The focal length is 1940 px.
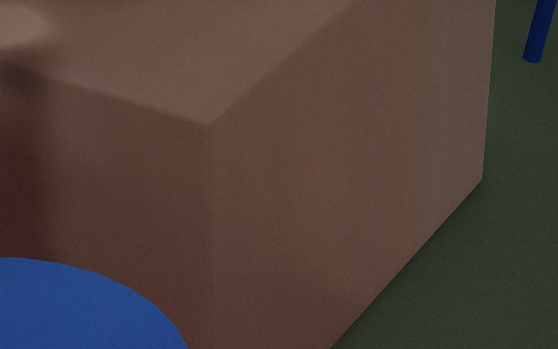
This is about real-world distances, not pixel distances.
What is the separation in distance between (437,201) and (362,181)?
0.776ft

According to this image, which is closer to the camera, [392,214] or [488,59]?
[392,214]

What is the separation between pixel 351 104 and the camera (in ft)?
6.290

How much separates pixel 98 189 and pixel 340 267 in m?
0.347

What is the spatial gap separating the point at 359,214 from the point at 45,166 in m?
0.383

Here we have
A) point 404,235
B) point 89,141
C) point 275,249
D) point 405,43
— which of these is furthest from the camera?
point 404,235

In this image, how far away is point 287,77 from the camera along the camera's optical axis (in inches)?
69.62

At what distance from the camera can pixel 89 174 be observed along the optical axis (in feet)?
5.757

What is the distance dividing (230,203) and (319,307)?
287mm

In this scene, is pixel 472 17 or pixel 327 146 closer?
pixel 327 146

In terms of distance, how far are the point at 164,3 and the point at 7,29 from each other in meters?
0.153

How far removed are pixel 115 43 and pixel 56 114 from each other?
91 mm

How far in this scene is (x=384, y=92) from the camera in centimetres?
198.2

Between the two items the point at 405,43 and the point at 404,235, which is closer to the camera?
the point at 405,43

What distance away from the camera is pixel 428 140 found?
6.998 ft

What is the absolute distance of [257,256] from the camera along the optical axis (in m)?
1.819

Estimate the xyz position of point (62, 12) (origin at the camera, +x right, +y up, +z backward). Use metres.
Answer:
(-0.204, 0.152, -1.826)

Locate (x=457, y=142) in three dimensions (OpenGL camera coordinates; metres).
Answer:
(0.204, 0.036, -2.217)

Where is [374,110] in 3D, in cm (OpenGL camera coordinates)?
(9.7, 6.5, -197.3)

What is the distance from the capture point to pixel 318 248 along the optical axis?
1.943m

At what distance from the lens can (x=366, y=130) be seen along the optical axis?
1.969 metres

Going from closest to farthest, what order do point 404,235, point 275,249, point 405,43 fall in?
1. point 275,249
2. point 405,43
3. point 404,235

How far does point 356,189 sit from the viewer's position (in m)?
1.988
